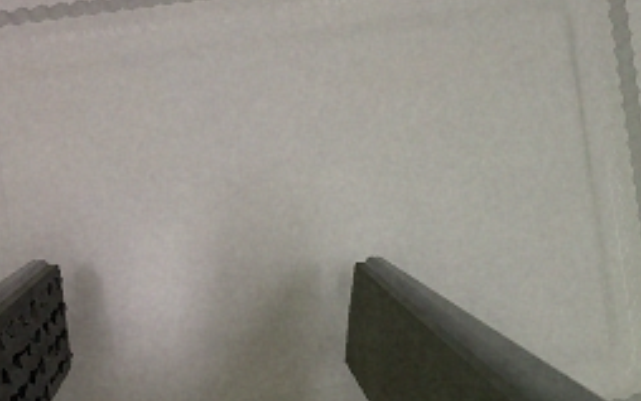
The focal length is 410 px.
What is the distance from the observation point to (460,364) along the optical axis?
0.05m

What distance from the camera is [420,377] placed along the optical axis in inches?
2.42

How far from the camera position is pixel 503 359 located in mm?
52

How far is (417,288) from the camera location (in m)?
0.07

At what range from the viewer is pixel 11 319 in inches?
2.01

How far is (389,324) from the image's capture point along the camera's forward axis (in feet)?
0.24

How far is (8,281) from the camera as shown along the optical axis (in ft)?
0.19
